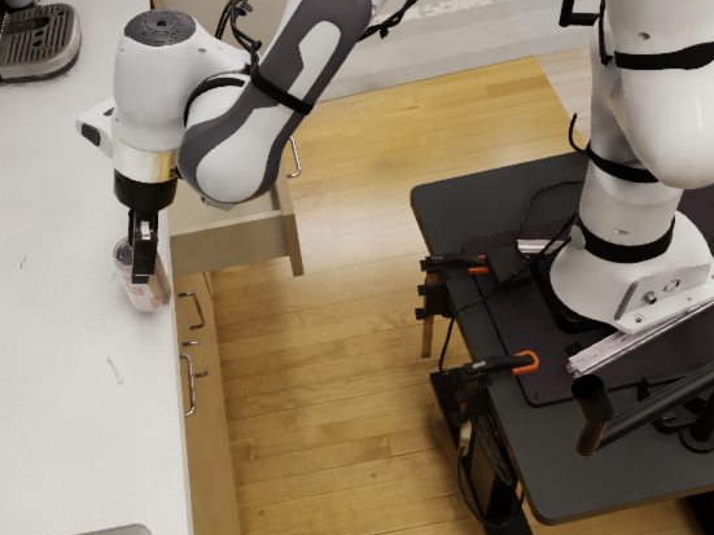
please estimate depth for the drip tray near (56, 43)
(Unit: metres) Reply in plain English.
Looking through the camera, the drip tray near (56, 43) is about 1.426m away.
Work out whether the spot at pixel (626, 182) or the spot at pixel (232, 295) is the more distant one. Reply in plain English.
Between the spot at pixel (232, 295) and the spot at pixel (626, 182), the one that lies farther from the camera is the spot at pixel (232, 295).
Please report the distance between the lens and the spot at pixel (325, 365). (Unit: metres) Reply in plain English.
The scene depth at the spot at pixel (325, 365) is 2.028m.
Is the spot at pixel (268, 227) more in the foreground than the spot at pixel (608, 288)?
no
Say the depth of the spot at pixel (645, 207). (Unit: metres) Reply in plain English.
The depth of the spot at pixel (645, 207) is 0.974m.
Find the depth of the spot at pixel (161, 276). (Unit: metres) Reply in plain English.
The distance from the camera to the spot at pixel (161, 276) is 1.049m.
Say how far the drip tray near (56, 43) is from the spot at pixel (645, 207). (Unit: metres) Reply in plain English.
Going straight from the drip tray near (56, 43) to the spot at pixel (645, 207) covers 1.042m.
